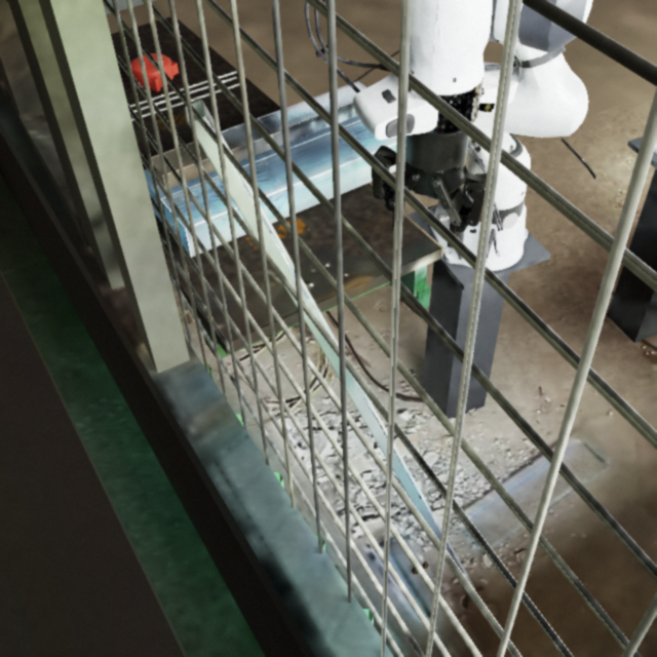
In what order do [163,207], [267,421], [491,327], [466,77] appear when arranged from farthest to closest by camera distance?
[267,421]
[491,327]
[163,207]
[466,77]

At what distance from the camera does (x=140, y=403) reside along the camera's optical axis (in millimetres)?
1582

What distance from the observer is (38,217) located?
74.45 inches

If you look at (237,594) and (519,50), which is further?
(237,594)

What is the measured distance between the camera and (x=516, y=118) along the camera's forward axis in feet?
4.47

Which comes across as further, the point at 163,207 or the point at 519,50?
the point at 519,50

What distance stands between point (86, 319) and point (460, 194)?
114.8 cm

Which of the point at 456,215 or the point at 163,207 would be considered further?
the point at 163,207

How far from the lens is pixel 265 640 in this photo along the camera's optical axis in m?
1.35

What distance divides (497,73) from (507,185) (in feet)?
0.66

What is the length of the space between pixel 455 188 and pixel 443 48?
186 millimetres

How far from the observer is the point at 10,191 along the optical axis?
234.8 centimetres

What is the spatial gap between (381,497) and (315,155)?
974 mm

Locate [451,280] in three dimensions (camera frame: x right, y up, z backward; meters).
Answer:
(0.255, 0.099, -1.718)

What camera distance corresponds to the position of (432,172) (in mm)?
933

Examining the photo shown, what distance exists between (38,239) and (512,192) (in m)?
1.29

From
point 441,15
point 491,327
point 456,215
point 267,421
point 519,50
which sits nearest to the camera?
point 441,15

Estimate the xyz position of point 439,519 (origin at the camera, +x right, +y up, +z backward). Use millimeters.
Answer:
(248, -426, -1838)

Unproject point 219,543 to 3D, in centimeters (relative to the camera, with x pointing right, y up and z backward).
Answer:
(-18.1, -35.7, -137.1)

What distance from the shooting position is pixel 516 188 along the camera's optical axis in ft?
4.86

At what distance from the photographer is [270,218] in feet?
3.69

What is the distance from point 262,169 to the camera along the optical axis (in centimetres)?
113.7

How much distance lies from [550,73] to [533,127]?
9.2cm
